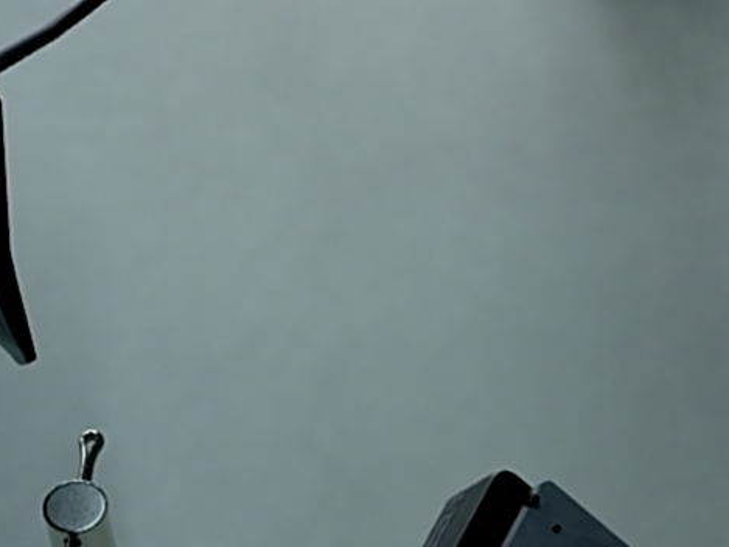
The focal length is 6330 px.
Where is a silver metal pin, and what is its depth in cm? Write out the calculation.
Location: (75, 518)
Edges: (43, 513), (108, 513)
Apparent size = 108 - 43 = 65 px
Physical size ≈ 2.0 cm
Depth = focal length * physical size / apparent size = 6330 * 2.0 / 65 = 194.8 cm
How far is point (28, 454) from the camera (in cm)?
202.5
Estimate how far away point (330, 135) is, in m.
2.10
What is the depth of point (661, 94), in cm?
209.5
